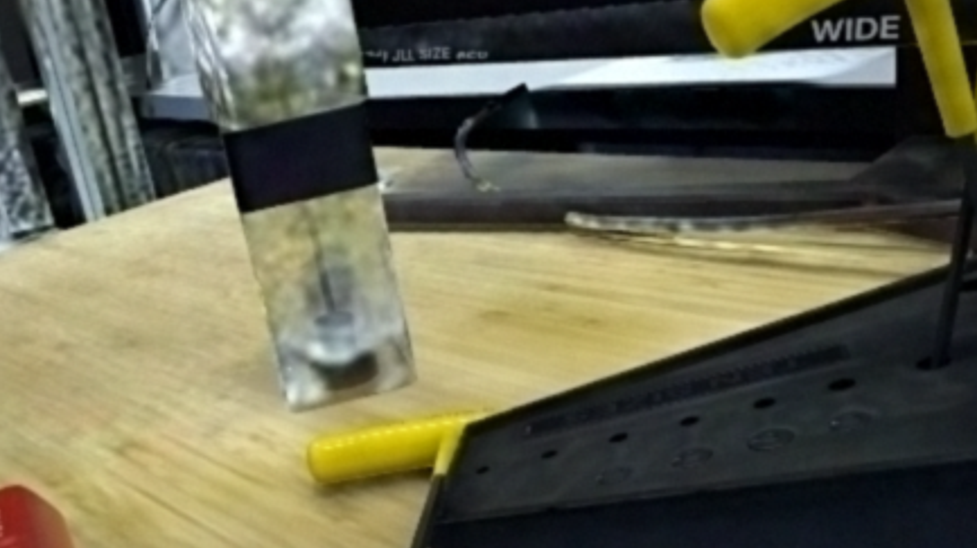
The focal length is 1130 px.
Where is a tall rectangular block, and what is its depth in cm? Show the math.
Location: (283, 84)
Endpoints: (230, 176), (371, 142)
Size in the image = sqrt((371 - 230)^2 + (176 - 142)^2) = 145 px
Real size: about 4.4 cm
Depth = focal length * real size / size in the image = 1130 * 4.4 / 145 = 34.3 cm
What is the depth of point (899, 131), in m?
0.482
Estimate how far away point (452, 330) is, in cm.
41.8
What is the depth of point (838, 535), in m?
0.204
